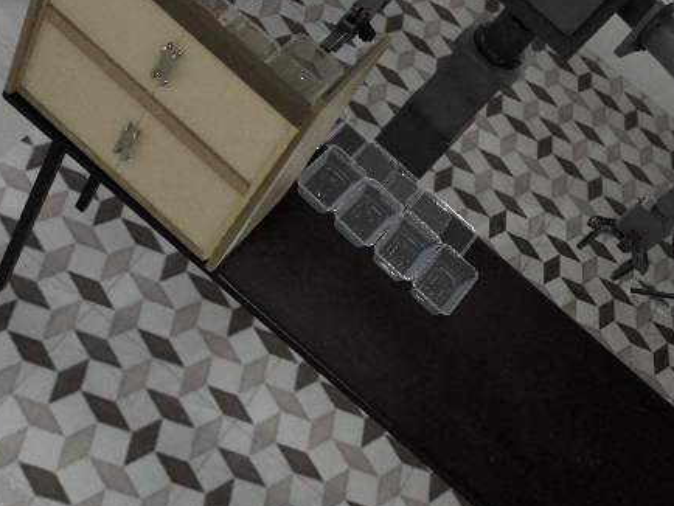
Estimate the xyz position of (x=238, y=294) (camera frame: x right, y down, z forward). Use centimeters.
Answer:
(-20.6, 8.6, 220.0)

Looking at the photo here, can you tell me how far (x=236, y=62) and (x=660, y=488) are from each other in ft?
4.65

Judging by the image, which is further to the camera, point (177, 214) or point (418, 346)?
point (418, 346)

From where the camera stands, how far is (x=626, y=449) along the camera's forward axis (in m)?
2.47

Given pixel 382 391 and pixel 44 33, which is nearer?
pixel 44 33

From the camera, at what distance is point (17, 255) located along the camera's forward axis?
2.63 metres

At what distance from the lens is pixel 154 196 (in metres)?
2.15

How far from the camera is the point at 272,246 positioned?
7.540ft

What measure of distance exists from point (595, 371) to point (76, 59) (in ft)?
4.59

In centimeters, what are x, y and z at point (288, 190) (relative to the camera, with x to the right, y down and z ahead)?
(-10.9, -14.0, 235.5)

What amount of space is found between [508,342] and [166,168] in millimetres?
912

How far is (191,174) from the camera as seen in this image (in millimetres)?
2049

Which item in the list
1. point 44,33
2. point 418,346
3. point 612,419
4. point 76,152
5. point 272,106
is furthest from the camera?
point 612,419

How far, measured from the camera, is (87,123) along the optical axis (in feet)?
6.99

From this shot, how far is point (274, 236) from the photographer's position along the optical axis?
7.586 ft

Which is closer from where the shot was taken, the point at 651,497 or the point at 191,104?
the point at 191,104

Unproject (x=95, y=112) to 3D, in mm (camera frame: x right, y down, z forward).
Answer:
(-484, -282, 2097)

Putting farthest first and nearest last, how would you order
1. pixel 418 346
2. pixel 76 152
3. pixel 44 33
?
pixel 418 346
pixel 76 152
pixel 44 33

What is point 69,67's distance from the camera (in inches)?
81.13

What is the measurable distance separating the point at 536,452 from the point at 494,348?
0.25m

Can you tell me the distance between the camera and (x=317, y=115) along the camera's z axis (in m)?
1.81

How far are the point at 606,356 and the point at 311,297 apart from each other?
0.79m

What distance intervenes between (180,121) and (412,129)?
0.84 meters
